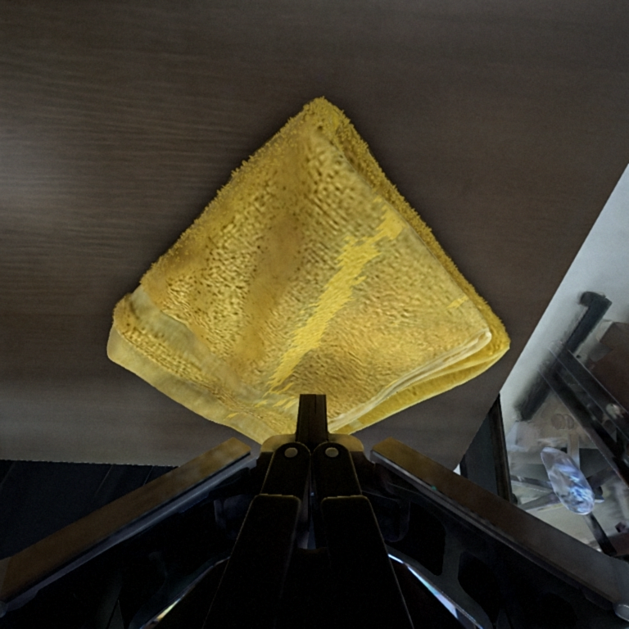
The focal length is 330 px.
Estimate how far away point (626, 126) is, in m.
0.140
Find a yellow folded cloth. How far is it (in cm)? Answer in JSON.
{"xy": [281, 277], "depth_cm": 14.4}
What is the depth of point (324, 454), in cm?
10.3
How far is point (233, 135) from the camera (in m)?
0.143
